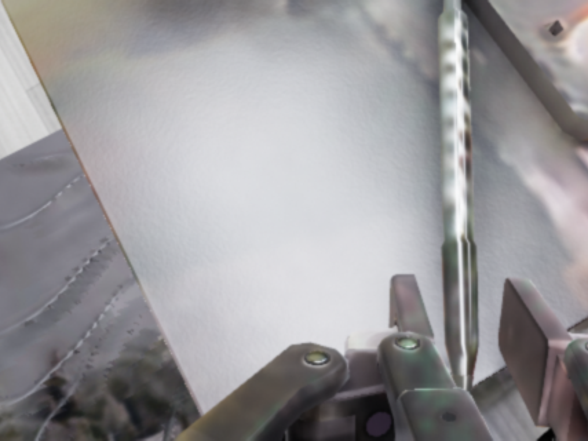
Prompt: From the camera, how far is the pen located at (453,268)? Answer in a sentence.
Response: It's roughly 184 mm from the lens.

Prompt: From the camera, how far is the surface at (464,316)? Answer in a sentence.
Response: It's roughly 179 mm from the lens.

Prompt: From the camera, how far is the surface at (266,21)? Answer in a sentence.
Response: It's roughly 227 mm from the lens.

